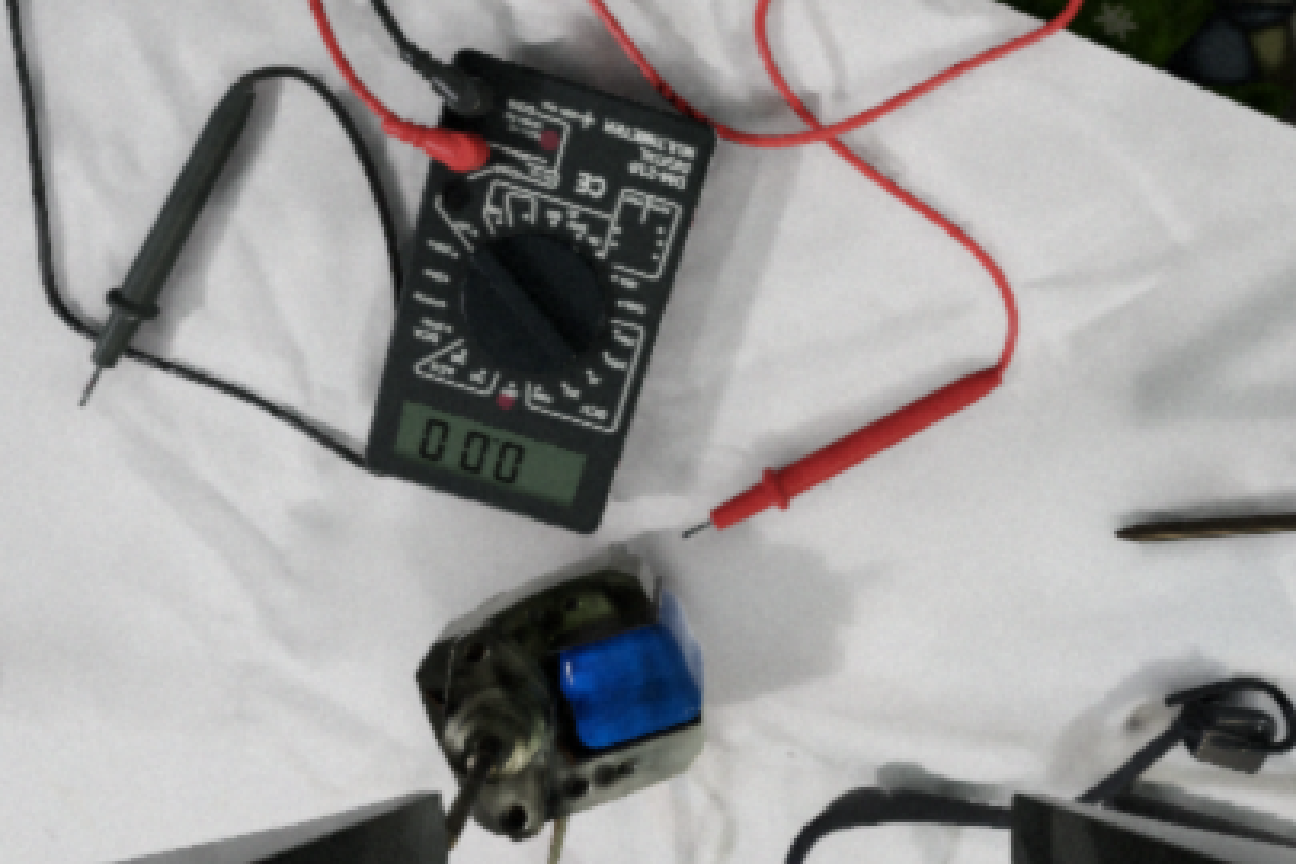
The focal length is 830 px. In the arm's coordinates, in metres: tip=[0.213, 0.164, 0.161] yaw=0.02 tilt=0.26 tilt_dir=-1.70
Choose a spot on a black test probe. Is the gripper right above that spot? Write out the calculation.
Black test probe: pixel (136, 299)
Spot straight below the gripper: (734, 518)
Error right in the picture: about -0.173 m
Error up in the picture: about 0.066 m
Picture right, in the arm's axes = (cos(yaw), sin(yaw)) = (cos(0.02), sin(0.02)) = (1.000, 0.020)
Picture up, in the arm's axes = (-sin(yaw), cos(yaw)) = (-0.020, 1.000)
Move = error right * picture right + error up * picture up = -0.173 * (1.000, 0.020) + 0.066 * (-0.020, 1.000) = (-0.174, 0.063) m
Goal = tip + move = (0.213, 0.164) + (-0.174, 0.063) = (0.039, 0.227) m
Length of the move = sqrt((-0.174)^2 + 0.063^2) = 0.185 m
Lined up (within 0.02 m)? 0.185 >= 0.02, so no
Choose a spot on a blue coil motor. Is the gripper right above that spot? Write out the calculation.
Blue coil motor: pixel (548, 632)
Spot straight below the gripper: (734, 518)
Error right in the picture: about -0.053 m
Error up in the picture: about -0.026 m
Picture right, in the arm's axes = (cos(yaw), sin(yaw)) = (cos(0.02), sin(0.02)) = (1.000, 0.020)
Picture up, in the arm's axes = (-sin(yaw), cos(yaw)) = (-0.020, 1.000)
Move = error right * picture right + error up * picture up = -0.053 * (1.000, 0.020) + (-0.026) * (-0.020, 1.000) = (-0.052, -0.027) m
Goal = tip + move = (0.213, 0.164) + (-0.052, -0.027) = (0.161, 0.137) m
Length of the move = sqrt((-0.052)^2 + (-0.027)^2) = 0.059 m
Lined up (within 0.02 m)? 0.059 >= 0.02, so no
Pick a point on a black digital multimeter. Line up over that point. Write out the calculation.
Black digital multimeter: pixel (571, 267)
Spot straight below the gripper: (734, 518)
Error right in the picture: about -0.042 m
Error up in the picture: about 0.079 m
Picture right, in the arm's axes = (cos(yaw), sin(yaw)) = (cos(0.02), sin(0.02)) = (1.000, 0.020)
Picture up, in the arm's axes = (-sin(yaw), cos(yaw)) = (-0.020, 1.000)
Move = error right * picture right + error up * picture up = -0.042 * (1.000, 0.020) + 0.079 * (-0.020, 1.000) = (-0.044, 0.078) m
Goal = tip + move = (0.213, 0.164) + (-0.044, 0.078) = (0.169, 0.242) m
Length of the move = sqrt((-0.044)^2 + 0.078^2) = 0.090 m
Lined up already (within 0.02 m)? 0.090 >= 0.02, so no
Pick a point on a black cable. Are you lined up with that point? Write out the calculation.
Black cable: pixel (830, 817)
Spot straight below the gripper: (734, 518)
Error right in the picture: about 0.031 m
Error up in the picture: about -0.096 m
Picture right, in the arm's axes = (cos(yaw), sin(yaw)) = (cos(0.02), sin(0.02)) = (1.000, 0.020)
Picture up, in the arm's axes = (-sin(yaw), cos(yaw)) = (-0.020, 1.000)
Move = error right * picture right + error up * picture up = 0.031 * (1.000, 0.020) + (-0.096) * (-0.020, 1.000) = (0.033, -0.095) m
Goal = tip + move = (0.213, 0.164) + (0.033, -0.095) = (0.246, 0.069) m
Length of the move = sqrt(0.033^2 + (-0.095)^2) = 0.101 m
Lined up (within 0.02 m)? 0.101 >= 0.02, so no
